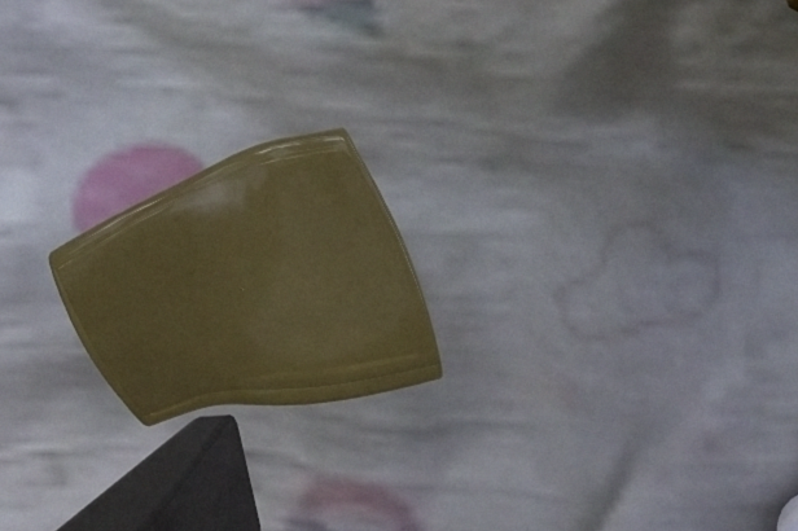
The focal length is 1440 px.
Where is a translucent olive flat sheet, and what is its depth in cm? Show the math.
Pixel: (314, 298)
Endpoints: (85, 349), (404, 243)
Size in pixels = √((404 − 85)² + (349 − 243)²) = 336 px
Actual size ≈ 4.5 cm
Distance from the camera = focal length × actual size / size in pixels = 1440 × 4.5 / 336 = 19.3 cm
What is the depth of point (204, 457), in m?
0.10
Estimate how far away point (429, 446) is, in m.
0.21
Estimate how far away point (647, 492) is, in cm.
20.4
